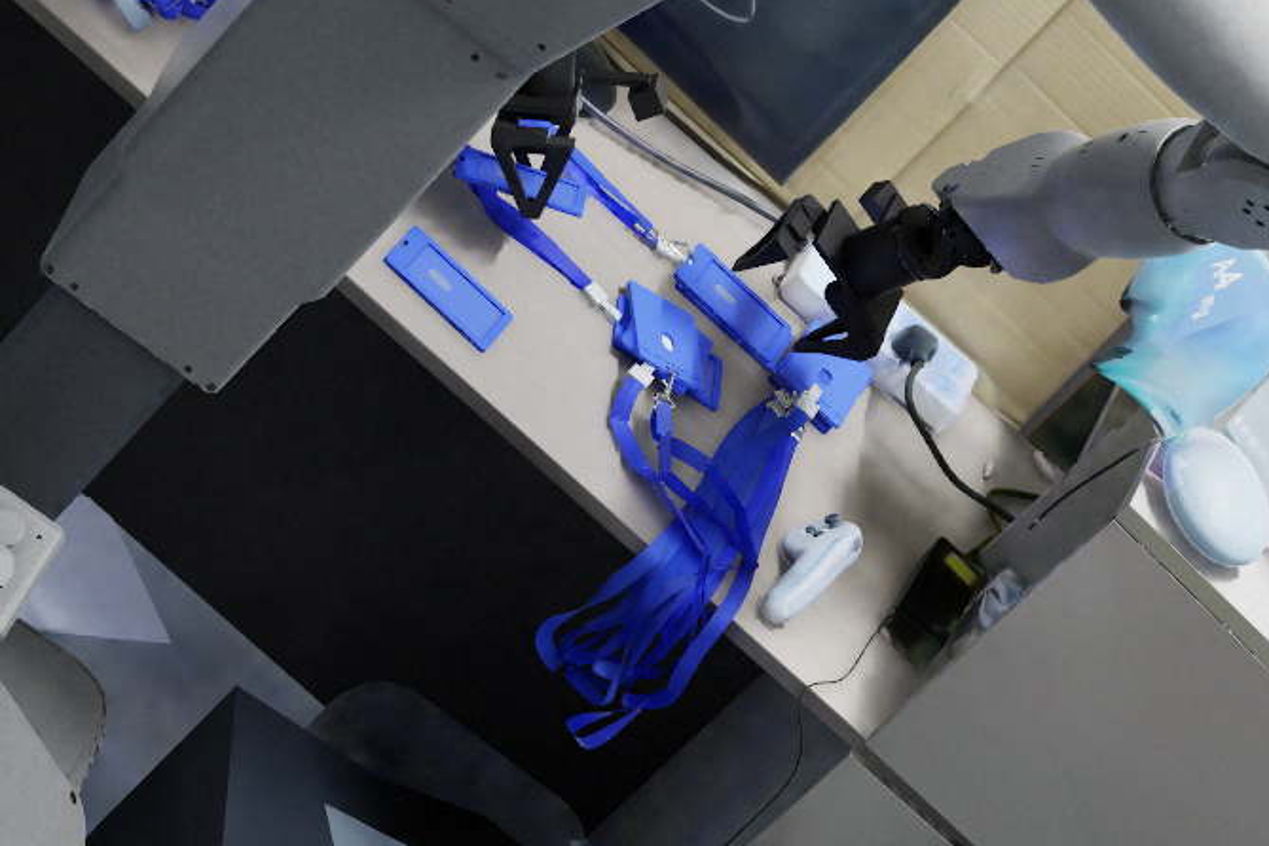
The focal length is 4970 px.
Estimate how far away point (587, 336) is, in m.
4.082
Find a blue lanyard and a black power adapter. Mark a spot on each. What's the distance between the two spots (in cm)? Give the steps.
Blue lanyard: at (642, 374), depth ≈ 406.0 cm
Black power adapter: at (951, 579), depth ≈ 413.2 cm
Gap in the image plane ≈ 30.8 cm
Depth gap = 413.2 - 406.0 = 7.2 cm
Distance = √(gap in the image plane² + depth gap²) = √(30.8² + 7.2²) = 31.6 cm
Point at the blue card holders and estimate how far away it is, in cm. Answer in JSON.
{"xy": [757, 315], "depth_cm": 425.6}
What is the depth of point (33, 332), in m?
3.725
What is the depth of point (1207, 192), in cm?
368.3
